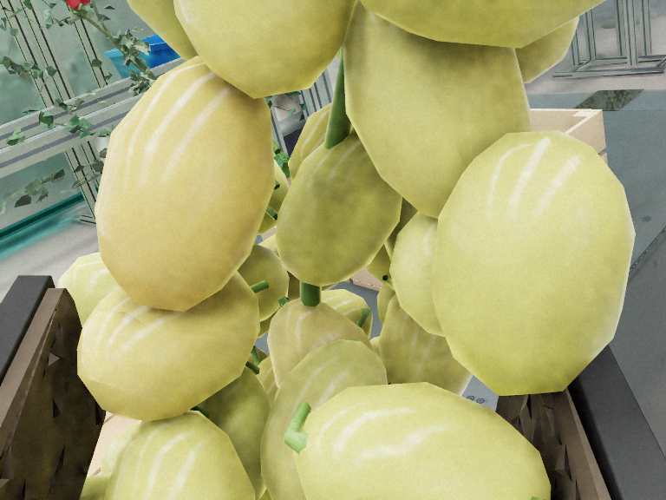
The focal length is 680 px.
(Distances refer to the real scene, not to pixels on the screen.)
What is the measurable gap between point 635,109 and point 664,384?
64.1 centimetres

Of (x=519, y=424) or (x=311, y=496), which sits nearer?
(x=311, y=496)

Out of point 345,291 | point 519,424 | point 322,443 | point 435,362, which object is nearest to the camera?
point 322,443

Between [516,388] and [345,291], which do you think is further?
[345,291]

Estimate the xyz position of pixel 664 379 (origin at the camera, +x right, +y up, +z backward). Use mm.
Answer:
(504, -197, -1037)

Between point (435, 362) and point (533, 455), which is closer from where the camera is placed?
point (533, 455)

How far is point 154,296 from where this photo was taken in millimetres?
69

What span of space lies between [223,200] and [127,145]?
0.011m

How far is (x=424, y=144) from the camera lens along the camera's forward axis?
6.3 centimetres

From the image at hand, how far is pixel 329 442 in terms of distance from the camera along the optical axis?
6.0 centimetres

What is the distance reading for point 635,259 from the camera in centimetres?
91.0

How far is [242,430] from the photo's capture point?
0.302ft

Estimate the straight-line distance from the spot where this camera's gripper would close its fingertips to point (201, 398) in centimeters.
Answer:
1.8

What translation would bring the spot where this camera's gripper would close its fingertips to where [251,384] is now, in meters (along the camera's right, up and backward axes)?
(-0.007, -0.005, -0.004)

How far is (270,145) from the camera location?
0.072 meters

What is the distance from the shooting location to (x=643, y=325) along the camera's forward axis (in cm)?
95.2

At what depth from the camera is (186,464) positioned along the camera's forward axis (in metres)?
0.074

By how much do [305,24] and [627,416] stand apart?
0.048 m

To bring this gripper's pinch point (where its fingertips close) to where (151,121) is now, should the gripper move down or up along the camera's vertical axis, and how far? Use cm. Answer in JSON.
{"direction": "up", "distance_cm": 2.6}

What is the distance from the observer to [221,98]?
6.6 centimetres

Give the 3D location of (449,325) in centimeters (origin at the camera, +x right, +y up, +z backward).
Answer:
(1.0, -0.7, -6.1)

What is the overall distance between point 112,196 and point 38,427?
0.028 m

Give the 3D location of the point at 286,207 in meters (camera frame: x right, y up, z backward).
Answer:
(-0.007, 0.006, -0.102)

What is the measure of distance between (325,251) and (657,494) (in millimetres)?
53

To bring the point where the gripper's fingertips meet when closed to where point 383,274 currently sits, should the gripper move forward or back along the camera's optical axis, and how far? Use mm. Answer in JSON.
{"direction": "forward", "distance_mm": 42}

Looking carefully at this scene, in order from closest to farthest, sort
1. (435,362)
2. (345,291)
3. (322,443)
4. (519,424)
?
(322,443)
(519,424)
(435,362)
(345,291)

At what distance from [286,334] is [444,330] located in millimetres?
49
